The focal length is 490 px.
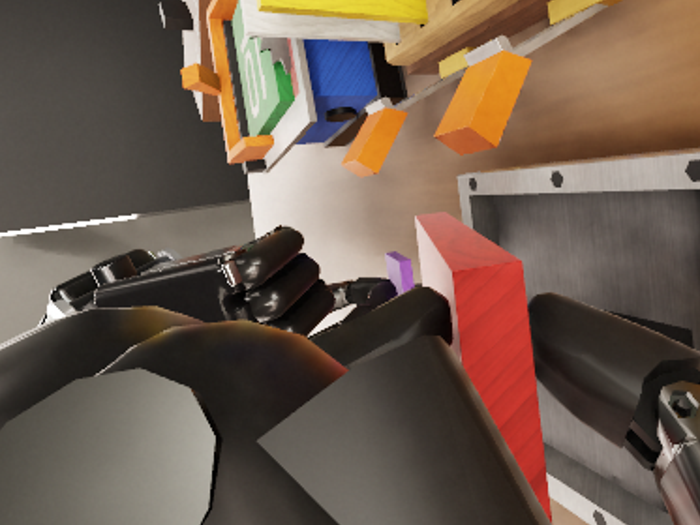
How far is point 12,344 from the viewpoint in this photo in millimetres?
32

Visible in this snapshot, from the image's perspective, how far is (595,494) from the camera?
0.617 feet

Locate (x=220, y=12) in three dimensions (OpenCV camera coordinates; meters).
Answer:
(-0.105, -0.218, 0.426)

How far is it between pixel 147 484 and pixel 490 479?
1.3 cm

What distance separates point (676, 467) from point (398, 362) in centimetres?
6.3

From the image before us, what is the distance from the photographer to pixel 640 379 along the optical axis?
7.0cm

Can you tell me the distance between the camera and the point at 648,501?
0.175 meters

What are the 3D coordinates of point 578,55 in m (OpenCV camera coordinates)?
(0.102, -0.092, 0.186)

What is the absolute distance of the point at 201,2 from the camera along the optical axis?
1.563 ft

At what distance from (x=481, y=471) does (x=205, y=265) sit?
248 mm

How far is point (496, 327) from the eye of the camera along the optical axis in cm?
8.1

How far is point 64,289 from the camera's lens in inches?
13.00

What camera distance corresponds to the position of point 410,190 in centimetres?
37.0

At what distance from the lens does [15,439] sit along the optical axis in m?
0.024

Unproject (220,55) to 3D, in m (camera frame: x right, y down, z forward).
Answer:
(-0.105, -0.184, 0.438)
